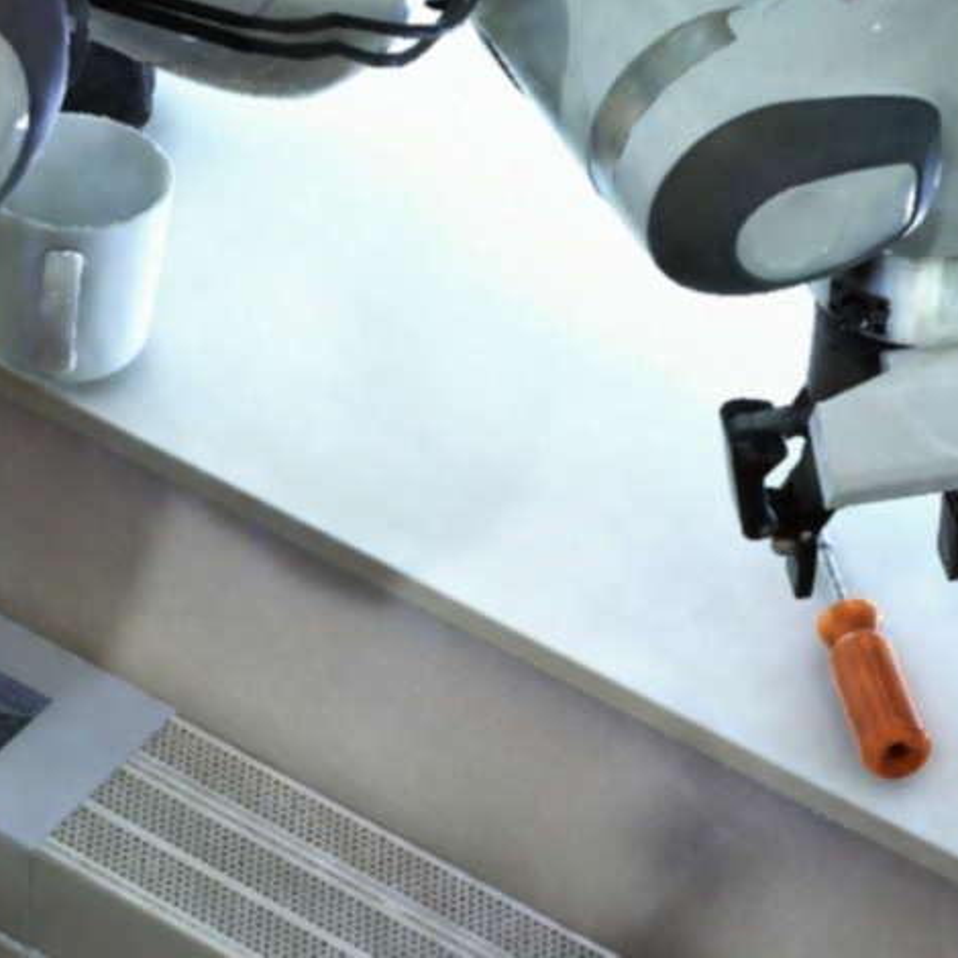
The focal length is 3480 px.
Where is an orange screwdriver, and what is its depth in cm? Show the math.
Location: (873, 726)
Edges: (829, 666), (890, 642)
Size in pixels = √((890 − 829)² + (666 − 642)²) = 66 px
Physical size ≈ 2.8 cm
Depth = focal length × physical size ÷ size in pixels = 3480 × 2.8 ÷ 66 = 147.6 cm
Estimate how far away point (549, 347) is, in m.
1.70
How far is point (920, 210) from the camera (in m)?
1.24
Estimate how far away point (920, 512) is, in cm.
163.8
